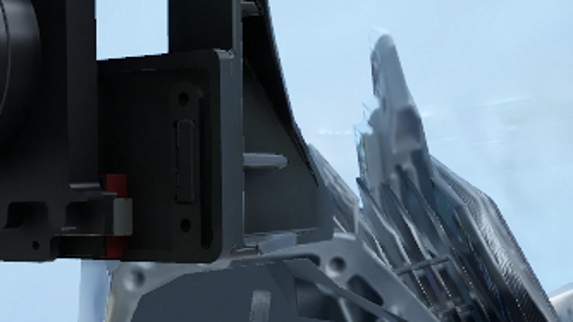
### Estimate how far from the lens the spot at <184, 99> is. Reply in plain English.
From where the picture was taken, the spot at <184, 99> is about 29.7 centimetres away.

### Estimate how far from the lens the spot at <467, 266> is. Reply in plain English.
From where the picture was taken, the spot at <467, 266> is about 58.9 centimetres away.

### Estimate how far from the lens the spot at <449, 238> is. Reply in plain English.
From where the picture was taken, the spot at <449, 238> is about 60.5 centimetres away.

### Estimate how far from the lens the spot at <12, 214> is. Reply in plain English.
From where the picture was taken, the spot at <12, 214> is about 30.4 centimetres away.

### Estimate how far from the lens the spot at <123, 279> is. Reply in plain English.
From where the picture was taken, the spot at <123, 279> is about 51.4 centimetres away.

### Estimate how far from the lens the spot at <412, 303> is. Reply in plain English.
From where the picture was taken, the spot at <412, 303> is about 55.3 centimetres away.

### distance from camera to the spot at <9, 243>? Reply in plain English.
The spot at <9, 243> sits 31.0 centimetres from the camera.

